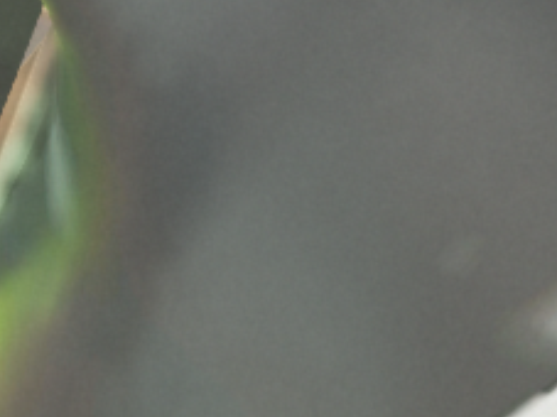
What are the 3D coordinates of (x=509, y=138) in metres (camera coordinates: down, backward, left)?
(-0.004, -0.088, -0.013)

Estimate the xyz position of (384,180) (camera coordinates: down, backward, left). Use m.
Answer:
(-0.002, -0.093, -0.006)

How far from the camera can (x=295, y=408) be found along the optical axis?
0.367 feet

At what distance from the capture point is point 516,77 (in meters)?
0.086

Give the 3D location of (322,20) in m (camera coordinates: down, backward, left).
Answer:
(-0.011, -0.088, -0.002)

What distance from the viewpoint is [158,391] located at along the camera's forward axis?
0.120 m

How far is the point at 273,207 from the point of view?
98 millimetres

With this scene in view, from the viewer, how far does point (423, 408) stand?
105 mm

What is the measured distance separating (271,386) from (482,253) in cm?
2.4

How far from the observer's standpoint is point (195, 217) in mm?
103

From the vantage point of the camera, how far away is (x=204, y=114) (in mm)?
97

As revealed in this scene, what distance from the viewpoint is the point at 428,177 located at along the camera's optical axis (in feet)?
0.300

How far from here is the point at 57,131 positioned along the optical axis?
0.398 feet
